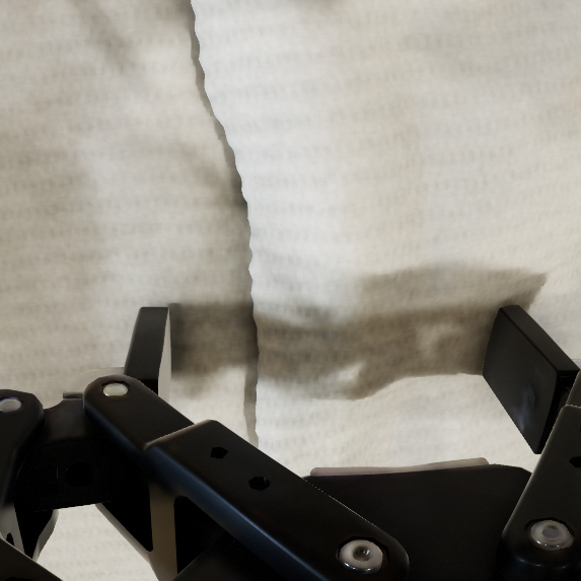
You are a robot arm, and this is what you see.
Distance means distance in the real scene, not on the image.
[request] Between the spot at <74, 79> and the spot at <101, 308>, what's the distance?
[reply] Approx. 0.057 meters.
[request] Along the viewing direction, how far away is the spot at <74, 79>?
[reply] Approx. 0.135 meters.
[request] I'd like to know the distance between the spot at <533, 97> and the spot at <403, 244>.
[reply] Approx. 0.045 meters.
